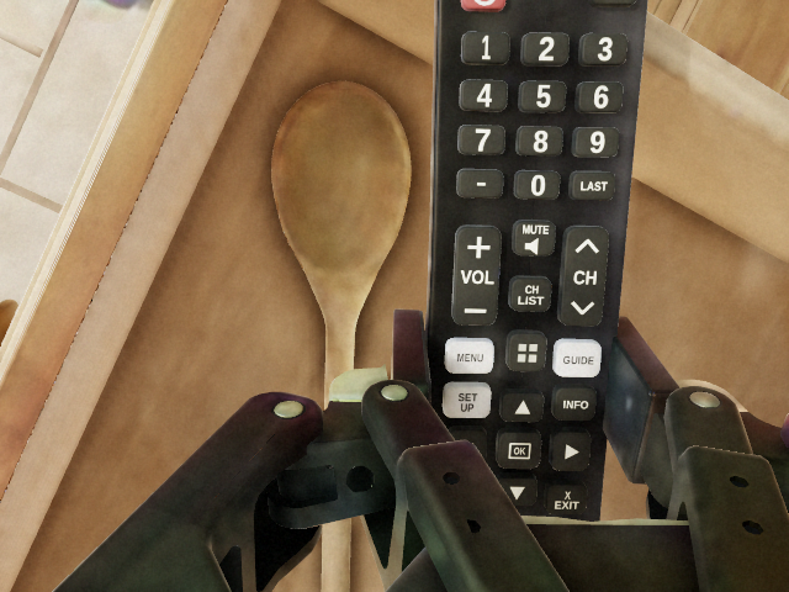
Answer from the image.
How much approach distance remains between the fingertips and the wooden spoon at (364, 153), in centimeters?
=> roughly 13.3 centimeters
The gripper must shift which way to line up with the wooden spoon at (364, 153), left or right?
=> left
